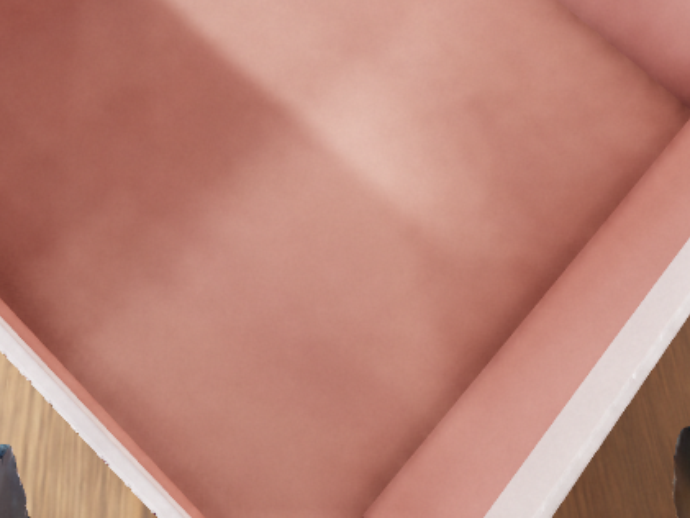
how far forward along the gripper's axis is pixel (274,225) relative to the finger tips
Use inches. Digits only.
3.3
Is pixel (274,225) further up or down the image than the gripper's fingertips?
up
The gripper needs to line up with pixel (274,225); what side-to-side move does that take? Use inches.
0.7 to the left
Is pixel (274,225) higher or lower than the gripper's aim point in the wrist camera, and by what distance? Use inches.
0.1 up
